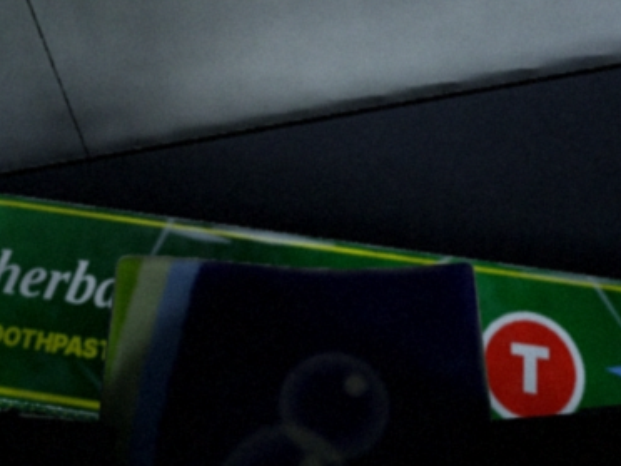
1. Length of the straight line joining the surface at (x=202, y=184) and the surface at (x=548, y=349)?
108 mm
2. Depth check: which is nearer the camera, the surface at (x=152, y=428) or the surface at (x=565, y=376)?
The surface at (x=152, y=428)
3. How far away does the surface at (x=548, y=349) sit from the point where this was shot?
201 mm
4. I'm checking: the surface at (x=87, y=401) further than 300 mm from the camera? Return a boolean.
False
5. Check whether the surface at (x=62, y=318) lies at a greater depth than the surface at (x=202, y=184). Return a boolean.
False
